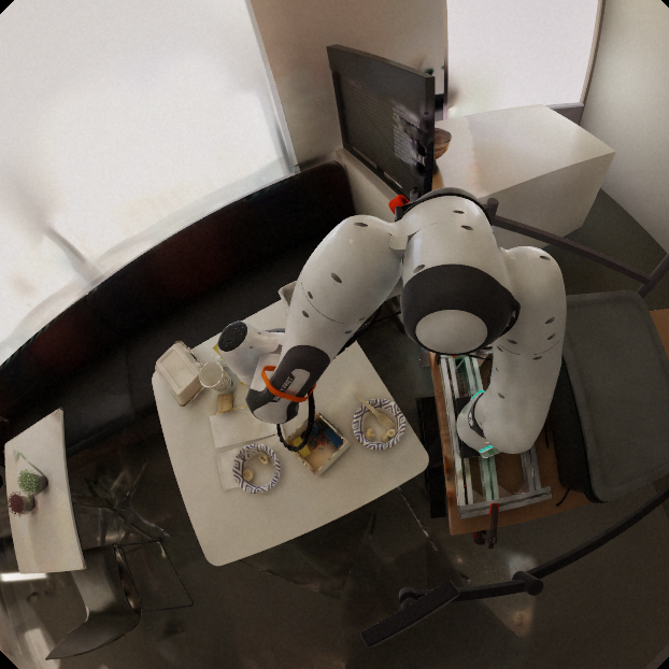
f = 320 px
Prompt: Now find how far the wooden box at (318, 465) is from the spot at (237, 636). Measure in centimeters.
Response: Approx. 139.7 cm

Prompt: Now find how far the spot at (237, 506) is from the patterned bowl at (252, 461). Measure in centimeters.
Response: Approx. 15.1 cm

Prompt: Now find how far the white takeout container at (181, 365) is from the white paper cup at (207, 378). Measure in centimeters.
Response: Approx. 13.0 cm

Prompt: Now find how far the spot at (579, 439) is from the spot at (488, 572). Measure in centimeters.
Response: Approx. 109.5 cm

